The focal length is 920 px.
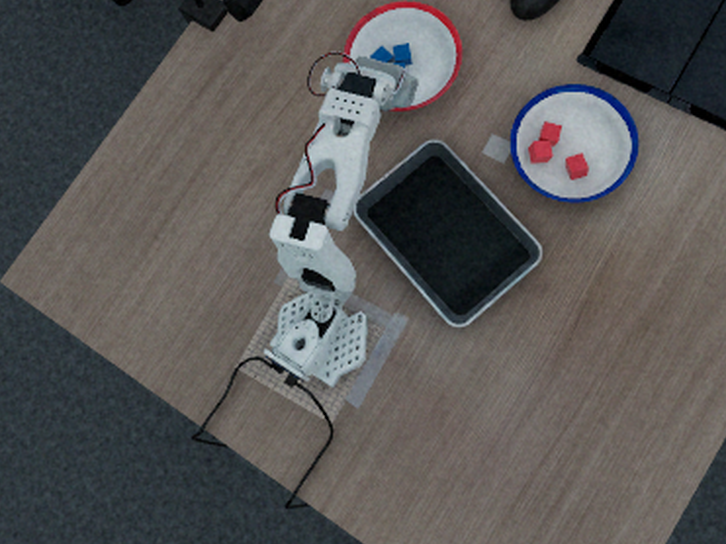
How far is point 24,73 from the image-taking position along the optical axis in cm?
204.8

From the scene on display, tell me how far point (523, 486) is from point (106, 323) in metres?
0.514

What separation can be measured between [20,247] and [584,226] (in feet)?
4.376

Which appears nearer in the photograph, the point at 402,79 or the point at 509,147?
the point at 402,79

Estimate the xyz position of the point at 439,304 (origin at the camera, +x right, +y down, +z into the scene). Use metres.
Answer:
(0.086, 0.035, 1.035)

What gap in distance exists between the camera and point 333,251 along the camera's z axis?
0.860 metres

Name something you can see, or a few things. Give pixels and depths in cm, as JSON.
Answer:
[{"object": "blue rimmed white dish", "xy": [611, 137], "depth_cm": 105.2}, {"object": "grey tray", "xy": [531, 243], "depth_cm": 103.0}]

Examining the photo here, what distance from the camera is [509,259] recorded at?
104.4 cm

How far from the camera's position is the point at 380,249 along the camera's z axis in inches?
42.19

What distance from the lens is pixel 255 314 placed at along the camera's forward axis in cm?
107.6

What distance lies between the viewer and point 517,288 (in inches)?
40.90

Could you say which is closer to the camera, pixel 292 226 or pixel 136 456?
pixel 292 226

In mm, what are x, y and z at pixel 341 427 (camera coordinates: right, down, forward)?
(-24, 172, 1032)

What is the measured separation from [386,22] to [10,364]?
3.903ft

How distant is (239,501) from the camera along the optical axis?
177.0cm

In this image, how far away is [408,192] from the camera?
3.540ft

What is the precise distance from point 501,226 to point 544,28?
256 millimetres

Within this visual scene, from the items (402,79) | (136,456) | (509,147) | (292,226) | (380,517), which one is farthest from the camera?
(136,456)
